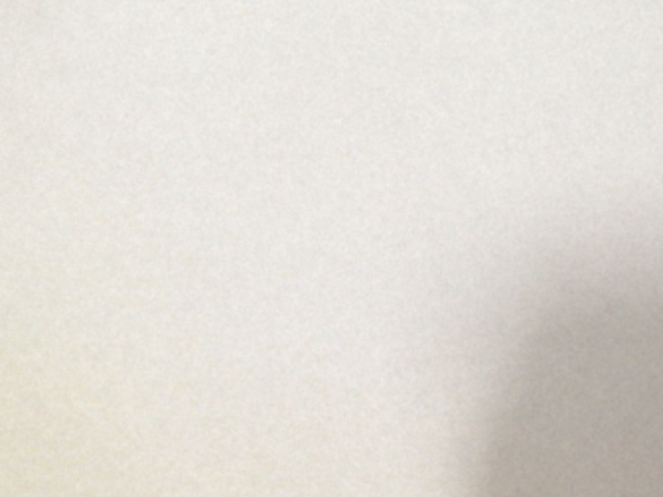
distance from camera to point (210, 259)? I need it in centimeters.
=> Roughly 18.0 cm.
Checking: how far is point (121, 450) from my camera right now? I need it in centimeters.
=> Roughly 18.6 cm.
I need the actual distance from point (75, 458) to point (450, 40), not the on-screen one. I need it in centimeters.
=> Roughly 7.1 cm.
